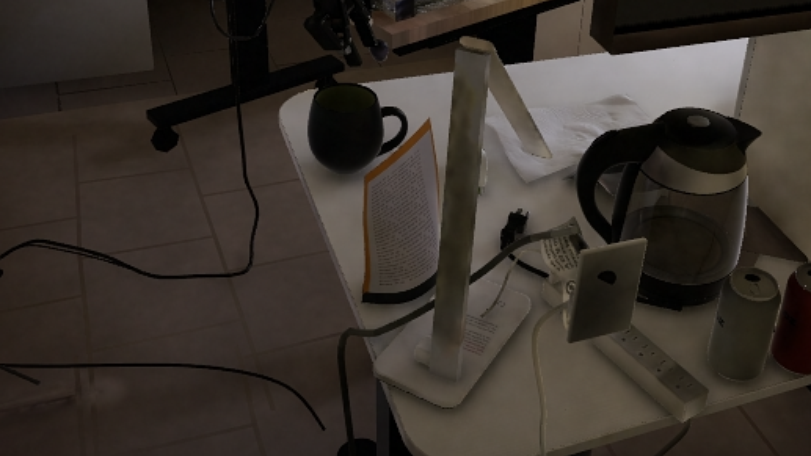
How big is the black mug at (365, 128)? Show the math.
Physical size ≈ 14.0 cm
Edge pixels: (307, 128), (407, 128)
Size in the image = 407 - 307 = 100 px
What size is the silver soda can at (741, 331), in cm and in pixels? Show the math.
Physical size ≈ 12.9 cm
Edge pixels: (730, 379), (757, 268)
Size in the image = √((757 - 730)² + (379 - 268)²) = 114 px
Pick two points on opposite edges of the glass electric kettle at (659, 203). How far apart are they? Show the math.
Physical size ≈ 22.9 cm
Edge pixels: (644, 289), (677, 108)
Size in the image = √((677 - 644)² + (289 - 108)²) = 184 px
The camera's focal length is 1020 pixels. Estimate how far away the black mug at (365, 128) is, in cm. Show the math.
Depth = focal length × physical size / size in the image = 1020 × 14.0 / 100 = 142.8 cm
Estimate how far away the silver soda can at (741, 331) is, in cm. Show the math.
Depth = focal length × physical size / size in the image = 1020 × 12.9 / 114 = 115.4 cm
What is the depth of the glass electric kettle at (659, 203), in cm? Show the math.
Depth = focal length × physical size / size in the image = 1020 × 22.9 / 184 = 126.9 cm
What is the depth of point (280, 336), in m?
2.196
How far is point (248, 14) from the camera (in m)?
2.727
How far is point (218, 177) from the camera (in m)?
2.682
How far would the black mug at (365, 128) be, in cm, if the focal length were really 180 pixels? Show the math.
Depth = focal length × physical size / size in the image = 180 × 14.0 / 100 = 25.2 cm
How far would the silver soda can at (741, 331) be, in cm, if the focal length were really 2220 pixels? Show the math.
Depth = focal length × physical size / size in the image = 2220 × 12.9 / 114 = 251.2 cm
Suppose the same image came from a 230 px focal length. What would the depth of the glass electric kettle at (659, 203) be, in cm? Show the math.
Depth = focal length × physical size / size in the image = 230 × 22.9 / 184 = 28.6 cm
